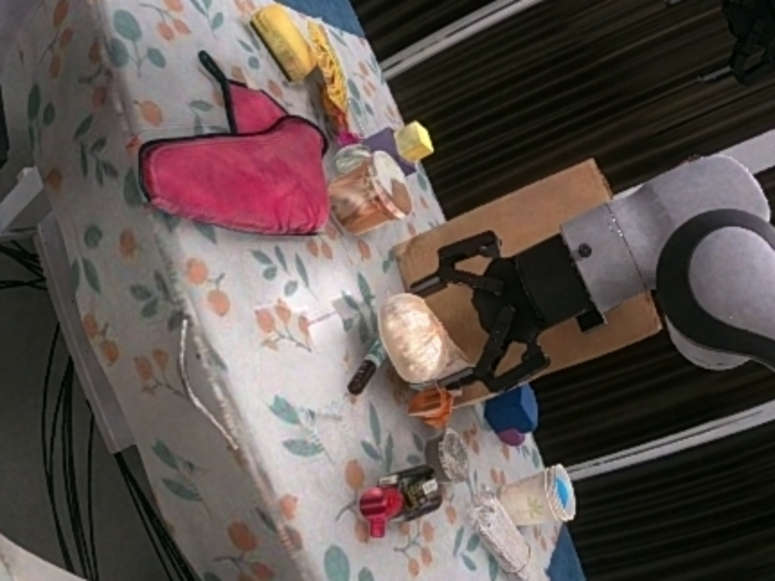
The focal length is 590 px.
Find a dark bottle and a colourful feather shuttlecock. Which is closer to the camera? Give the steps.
Dark bottle: at (419, 482), depth: about 51.7 cm
Colourful feather shuttlecock: at (337, 105), depth: about 67.1 cm
Comparison: 51.7 < 67.1
Answer: dark bottle
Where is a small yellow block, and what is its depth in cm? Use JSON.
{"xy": [407, 144], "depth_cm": 72.7}
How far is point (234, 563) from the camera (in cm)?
43.0
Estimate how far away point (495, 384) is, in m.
0.52
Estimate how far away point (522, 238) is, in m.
0.65
